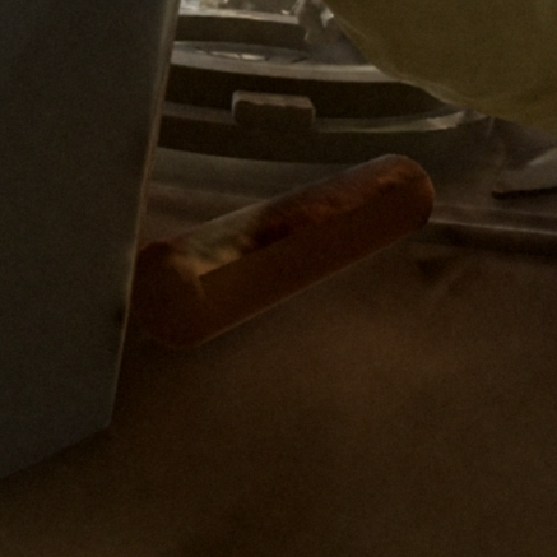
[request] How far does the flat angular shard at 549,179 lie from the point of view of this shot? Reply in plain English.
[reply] Roughly 260 millimeters.
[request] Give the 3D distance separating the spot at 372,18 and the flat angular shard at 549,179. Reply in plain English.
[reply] ~130 millimeters
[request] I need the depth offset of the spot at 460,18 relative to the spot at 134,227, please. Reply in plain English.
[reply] The spot at 460,18 sits 34 millimeters further back.
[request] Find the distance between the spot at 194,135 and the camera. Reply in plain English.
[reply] Close to 237 millimeters.
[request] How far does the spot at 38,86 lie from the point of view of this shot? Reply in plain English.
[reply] The camera is 104 millimeters from the spot at 38,86.
